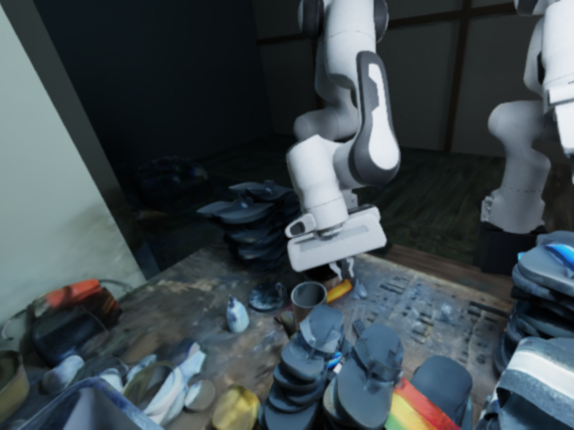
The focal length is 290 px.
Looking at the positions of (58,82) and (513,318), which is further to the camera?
(58,82)

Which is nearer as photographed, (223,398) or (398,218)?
(223,398)

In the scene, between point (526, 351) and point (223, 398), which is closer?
point (526, 351)

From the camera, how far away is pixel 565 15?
14.81 inches

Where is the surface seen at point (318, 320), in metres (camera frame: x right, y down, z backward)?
(0.065, 0.200, -0.538)

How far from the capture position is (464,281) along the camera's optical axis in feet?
2.992

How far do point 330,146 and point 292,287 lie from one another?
41.2 cm

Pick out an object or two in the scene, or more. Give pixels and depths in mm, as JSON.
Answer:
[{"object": "blue strap flip flop", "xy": [558, 255], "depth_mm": 444}]

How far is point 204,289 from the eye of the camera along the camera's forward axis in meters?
0.848

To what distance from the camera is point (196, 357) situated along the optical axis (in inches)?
25.41

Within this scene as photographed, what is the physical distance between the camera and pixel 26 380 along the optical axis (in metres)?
0.655

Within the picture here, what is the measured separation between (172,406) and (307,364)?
0.875 ft

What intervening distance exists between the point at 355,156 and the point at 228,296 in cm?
53.2

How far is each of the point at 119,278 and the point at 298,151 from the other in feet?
2.164

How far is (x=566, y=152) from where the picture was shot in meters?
0.356

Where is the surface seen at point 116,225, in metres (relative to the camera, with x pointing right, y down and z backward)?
(-0.445, 0.028, -0.833)

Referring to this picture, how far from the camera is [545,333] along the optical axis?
0.394 m

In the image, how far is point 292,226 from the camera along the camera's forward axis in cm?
56.2
